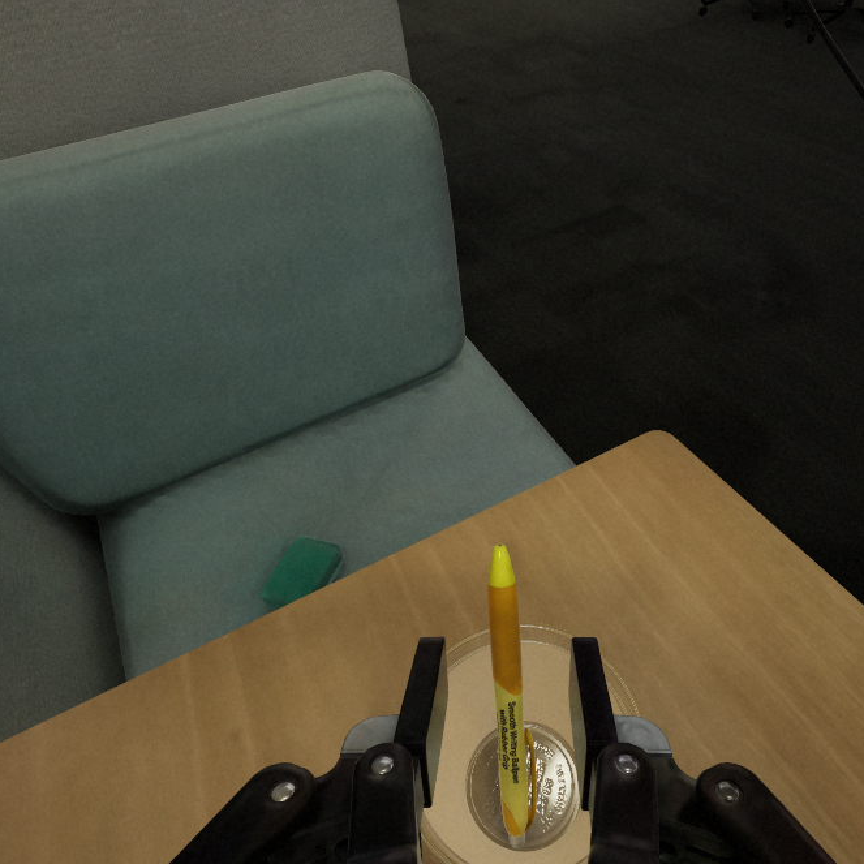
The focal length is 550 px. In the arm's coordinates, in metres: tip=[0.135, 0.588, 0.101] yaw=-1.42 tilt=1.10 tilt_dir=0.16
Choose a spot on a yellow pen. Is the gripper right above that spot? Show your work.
Yellow pen: at (515, 785)
Spot straight below the gripper: (513, 747)
Gap right in the image ~ 0.000 m
Gap up in the image ~ -0.011 m
Image right, in the arm's axes = (cos(yaw), sin(yaw)) = (cos(-1.42), sin(-1.42)) = (0.150, -0.989)
Image up, in the arm's axes = (-sin(yaw), cos(yaw)) = (0.989, 0.150)
Move = gap right * image right + gap up * image up = 0.000 * (0.150, -0.989) + (-0.011) * (0.989, 0.150) = (-0.011, -0.002) m
Goal = tip + move = (0.135, 0.588) + (-0.011, -0.002) = (0.124, 0.586) m
Distance to move = sqrt((-0.011)**2 + (-0.002)**2) = 0.011 m
Lined up (within 0.02 m)? 0.011 < 0.02, so yes
